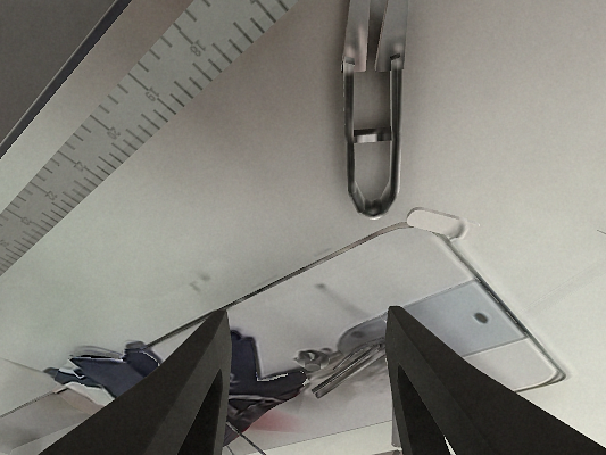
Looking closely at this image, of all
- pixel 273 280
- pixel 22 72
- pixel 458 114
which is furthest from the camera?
pixel 22 72

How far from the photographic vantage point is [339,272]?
21.9 cm

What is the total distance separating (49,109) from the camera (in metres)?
0.162

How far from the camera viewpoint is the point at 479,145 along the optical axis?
0.164m

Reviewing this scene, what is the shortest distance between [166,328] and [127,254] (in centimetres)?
6.7

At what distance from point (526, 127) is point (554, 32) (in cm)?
3.3

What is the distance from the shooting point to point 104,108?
160 mm

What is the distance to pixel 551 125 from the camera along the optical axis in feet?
0.516

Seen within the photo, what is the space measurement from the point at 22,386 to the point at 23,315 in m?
0.112

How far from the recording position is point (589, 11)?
13.1 cm

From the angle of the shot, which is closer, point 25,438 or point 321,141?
point 321,141

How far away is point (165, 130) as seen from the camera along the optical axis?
6.54 inches

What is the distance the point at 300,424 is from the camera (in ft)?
1.174

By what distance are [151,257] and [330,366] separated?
0.448ft

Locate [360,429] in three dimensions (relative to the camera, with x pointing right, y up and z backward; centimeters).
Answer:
(4.6, -16.2, -35.9)

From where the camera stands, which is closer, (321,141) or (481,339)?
(321,141)

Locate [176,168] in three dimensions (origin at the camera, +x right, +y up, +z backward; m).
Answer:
(-0.051, 0.024, -0.179)

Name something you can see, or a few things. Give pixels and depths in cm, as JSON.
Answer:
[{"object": "thread snips", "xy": [351, 59], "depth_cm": 13.8}]
